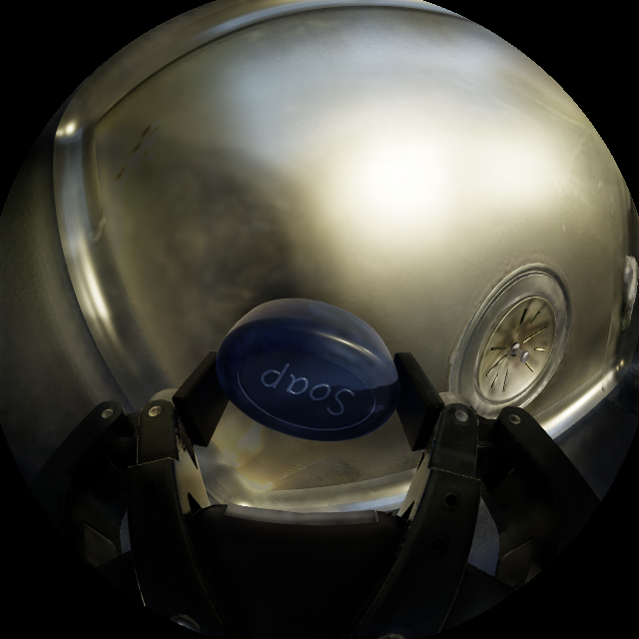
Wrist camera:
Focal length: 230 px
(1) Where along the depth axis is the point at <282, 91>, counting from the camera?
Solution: 6.7 cm
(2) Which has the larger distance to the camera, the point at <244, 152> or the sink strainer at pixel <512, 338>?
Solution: The sink strainer at pixel <512, 338>
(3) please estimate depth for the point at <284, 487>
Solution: 15.9 cm
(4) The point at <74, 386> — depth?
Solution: 7.2 cm
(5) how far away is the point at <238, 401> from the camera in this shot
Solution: 8.6 cm
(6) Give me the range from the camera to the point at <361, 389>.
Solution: 8.1 cm
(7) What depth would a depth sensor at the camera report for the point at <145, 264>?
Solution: 9.7 cm
